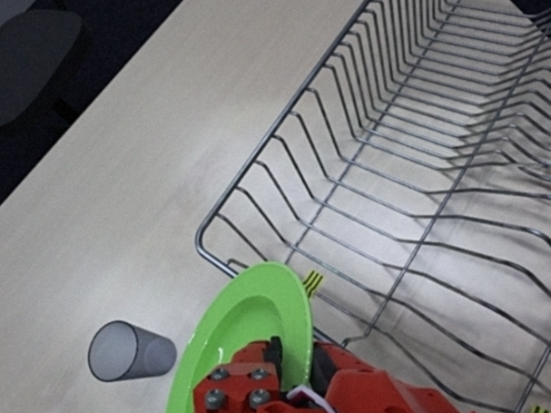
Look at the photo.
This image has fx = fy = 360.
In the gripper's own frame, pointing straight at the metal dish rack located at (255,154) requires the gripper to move up.
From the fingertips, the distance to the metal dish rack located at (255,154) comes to 15.4 centimeters.
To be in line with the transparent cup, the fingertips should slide 12.5 centimeters left.
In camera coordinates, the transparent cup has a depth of 31.0 centimeters.
